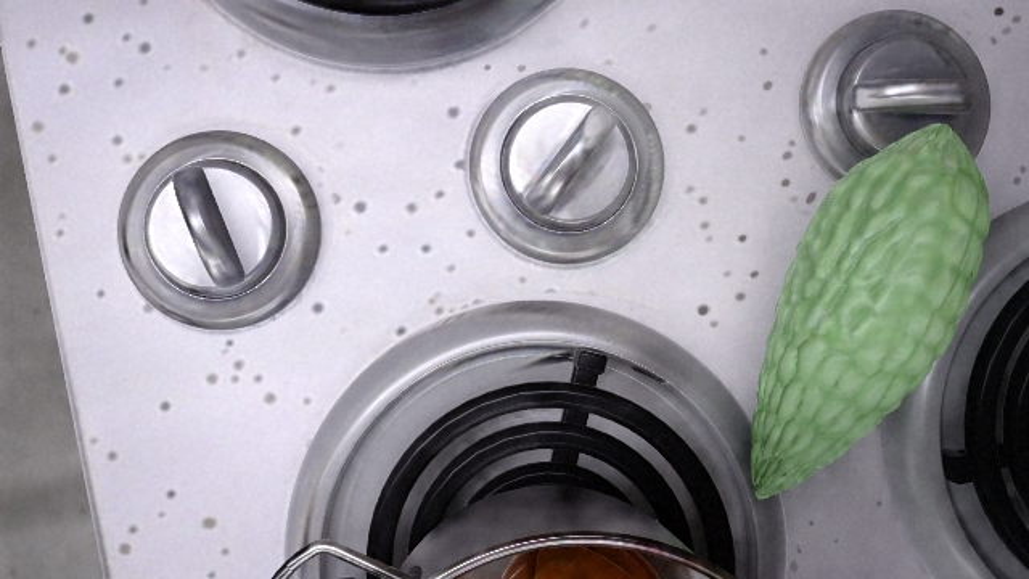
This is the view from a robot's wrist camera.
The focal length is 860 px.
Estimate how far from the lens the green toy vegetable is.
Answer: 0.195 m
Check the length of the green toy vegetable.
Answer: 0.093 m
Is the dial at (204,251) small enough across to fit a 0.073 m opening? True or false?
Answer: true
